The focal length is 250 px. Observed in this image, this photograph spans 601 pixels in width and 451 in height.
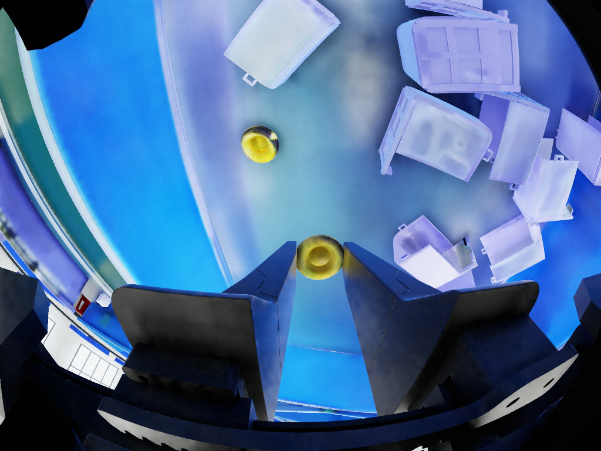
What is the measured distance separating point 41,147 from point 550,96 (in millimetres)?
473

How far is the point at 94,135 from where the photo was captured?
0.261ft

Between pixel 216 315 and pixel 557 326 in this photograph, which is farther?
pixel 557 326

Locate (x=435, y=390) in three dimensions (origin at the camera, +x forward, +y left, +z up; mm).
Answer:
(40, -28, -35)

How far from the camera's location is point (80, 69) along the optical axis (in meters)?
0.06

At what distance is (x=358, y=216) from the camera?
0.16 metres

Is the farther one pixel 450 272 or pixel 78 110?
pixel 450 272

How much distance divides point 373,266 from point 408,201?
0.08 m

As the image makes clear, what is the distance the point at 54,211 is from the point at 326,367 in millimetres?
488

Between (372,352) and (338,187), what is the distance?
0.10m

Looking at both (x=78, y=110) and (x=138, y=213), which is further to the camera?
(x=138, y=213)

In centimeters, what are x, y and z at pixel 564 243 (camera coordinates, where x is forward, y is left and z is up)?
(10.0, -17.0, -1.1)

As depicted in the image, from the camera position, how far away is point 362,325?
8.3cm

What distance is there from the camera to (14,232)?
0.809 feet

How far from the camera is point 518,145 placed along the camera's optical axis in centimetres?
7.8

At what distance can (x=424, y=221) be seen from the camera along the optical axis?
147 millimetres

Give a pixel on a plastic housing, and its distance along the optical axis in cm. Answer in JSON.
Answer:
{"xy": [465, 48], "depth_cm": 5.5}

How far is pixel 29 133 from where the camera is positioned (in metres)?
0.18
